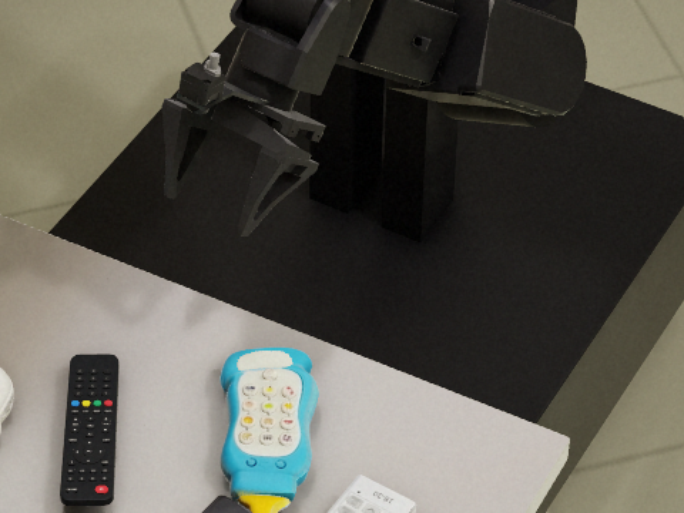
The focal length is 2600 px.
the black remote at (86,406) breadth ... 0.04 meters.
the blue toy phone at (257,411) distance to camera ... 2.01 meters.
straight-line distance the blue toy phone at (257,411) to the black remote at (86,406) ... 0.14 meters.
